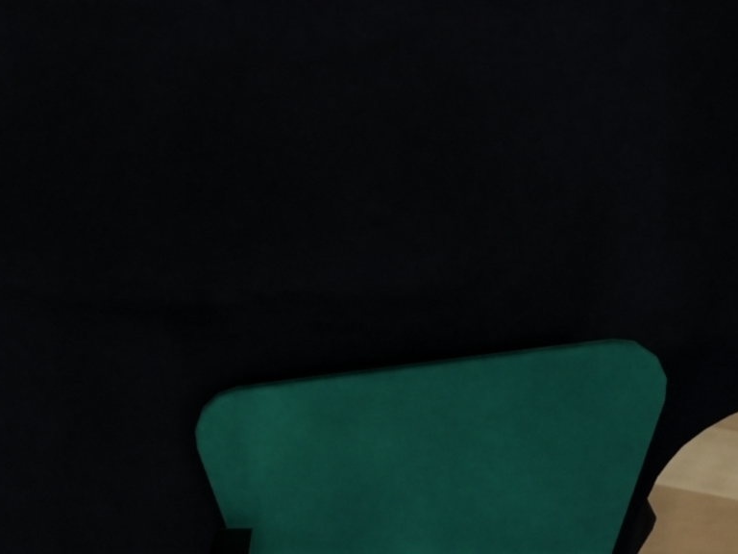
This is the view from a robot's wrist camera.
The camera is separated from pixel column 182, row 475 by 6.3 inches.
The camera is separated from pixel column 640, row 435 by 6.1 inches.
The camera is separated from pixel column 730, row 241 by 7.2 inches.
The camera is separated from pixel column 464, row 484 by 6.1 inches.
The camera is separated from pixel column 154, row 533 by 6.4 inches.
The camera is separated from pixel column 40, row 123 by 6.1 inches.
